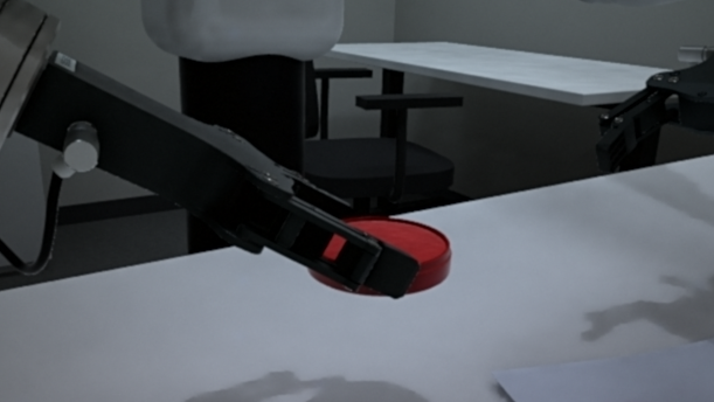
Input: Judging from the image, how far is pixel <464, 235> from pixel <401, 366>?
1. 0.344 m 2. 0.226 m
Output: 2.
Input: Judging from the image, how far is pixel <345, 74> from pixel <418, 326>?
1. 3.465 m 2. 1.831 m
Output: 2.
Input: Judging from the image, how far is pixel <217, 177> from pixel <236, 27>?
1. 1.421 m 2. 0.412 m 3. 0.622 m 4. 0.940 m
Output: 2.
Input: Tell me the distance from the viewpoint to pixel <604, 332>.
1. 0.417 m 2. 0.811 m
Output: 1.
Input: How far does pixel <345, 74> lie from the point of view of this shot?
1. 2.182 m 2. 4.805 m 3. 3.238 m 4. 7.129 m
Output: 1.
